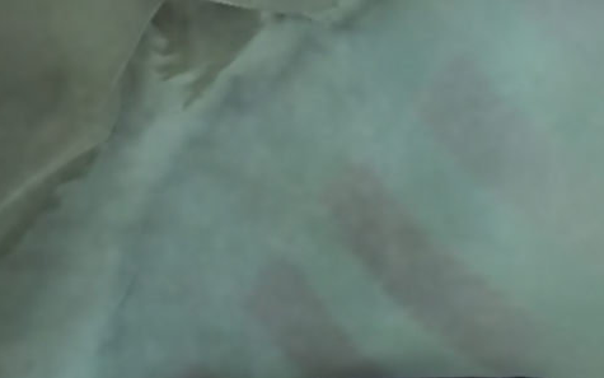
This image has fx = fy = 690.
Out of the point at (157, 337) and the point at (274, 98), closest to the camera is the point at (274, 98).
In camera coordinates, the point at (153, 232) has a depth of 18 cm.
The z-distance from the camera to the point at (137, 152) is 16 cm.
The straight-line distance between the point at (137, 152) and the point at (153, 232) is 3 cm.
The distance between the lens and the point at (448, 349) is 18 cm.
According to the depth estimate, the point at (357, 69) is 15 cm from the camera.
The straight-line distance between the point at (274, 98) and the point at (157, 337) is 8 cm.
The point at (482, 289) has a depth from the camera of 17 cm.
